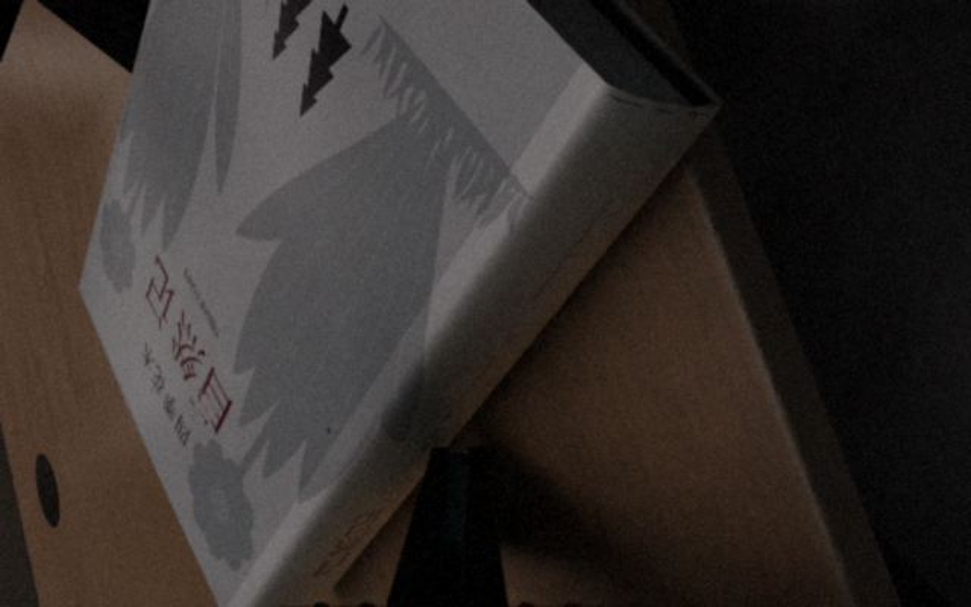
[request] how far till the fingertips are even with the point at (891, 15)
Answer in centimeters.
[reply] 12.2cm
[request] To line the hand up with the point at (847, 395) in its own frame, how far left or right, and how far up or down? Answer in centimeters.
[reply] 15.0cm to the right, then 1.7cm down
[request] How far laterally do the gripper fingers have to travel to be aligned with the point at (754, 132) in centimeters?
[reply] 11.9cm to the right
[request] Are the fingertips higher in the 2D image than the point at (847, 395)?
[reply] no
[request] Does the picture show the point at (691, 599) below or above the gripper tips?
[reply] below
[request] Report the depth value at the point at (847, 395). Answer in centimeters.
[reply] 30.8cm
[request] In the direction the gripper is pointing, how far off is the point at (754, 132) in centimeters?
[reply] 15.2cm
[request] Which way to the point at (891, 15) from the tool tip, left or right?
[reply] right
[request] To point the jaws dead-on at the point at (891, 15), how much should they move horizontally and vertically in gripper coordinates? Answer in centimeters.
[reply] 15.4cm to the right, then 12.4cm up
